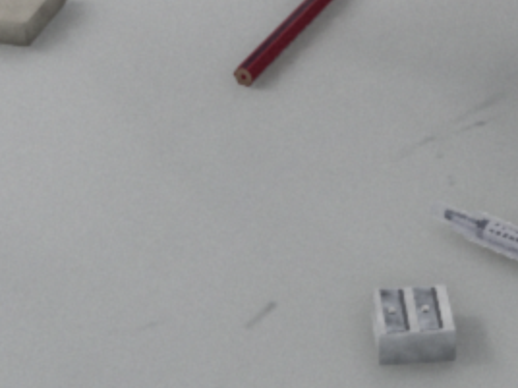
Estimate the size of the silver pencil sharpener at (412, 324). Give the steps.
True size ≈ 2.6 cm
Edge pixels: (373, 327), (453, 322)
Apparent size = sqrt((453 - 373)^2 + (327 - 322)^2) = 80 px
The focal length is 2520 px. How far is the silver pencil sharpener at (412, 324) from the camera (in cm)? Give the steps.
Distance from the camera = focal length * true size / apparent size = 2520 * 2.6 / 80 = 81.9 cm
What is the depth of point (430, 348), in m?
0.800
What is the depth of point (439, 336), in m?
0.798
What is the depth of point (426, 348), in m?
0.800
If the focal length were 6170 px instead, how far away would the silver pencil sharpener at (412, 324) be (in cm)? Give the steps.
Distance from the camera = focal length * true size / apparent size = 6170 * 2.6 / 80 = 200.5 cm
